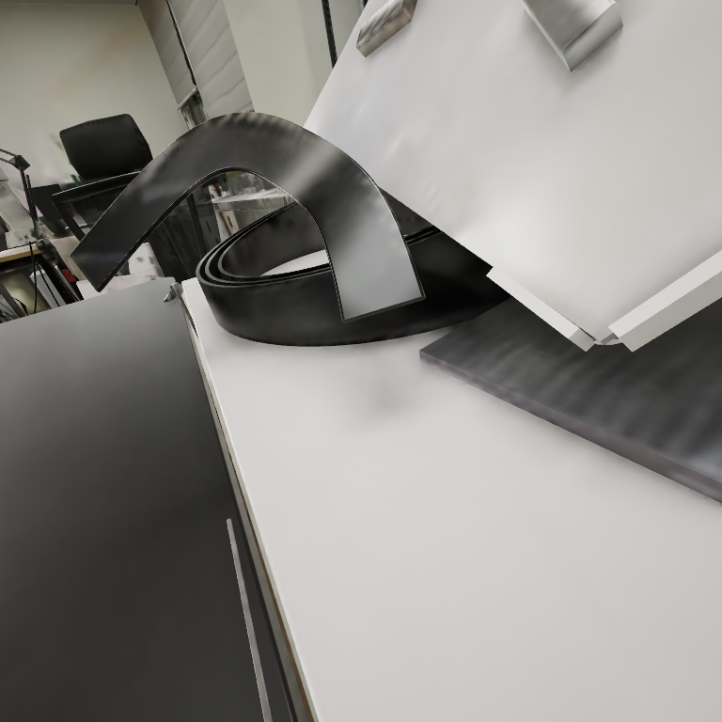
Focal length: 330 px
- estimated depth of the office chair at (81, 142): 103 centimetres
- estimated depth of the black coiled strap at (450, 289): 14 centimetres
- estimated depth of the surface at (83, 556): 18 centimetres
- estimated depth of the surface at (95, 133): 103 centimetres
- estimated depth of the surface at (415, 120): 13 centimetres
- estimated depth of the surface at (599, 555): 6 centimetres
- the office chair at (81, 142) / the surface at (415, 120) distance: 140 centimetres
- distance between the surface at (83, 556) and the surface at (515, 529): 23 centimetres
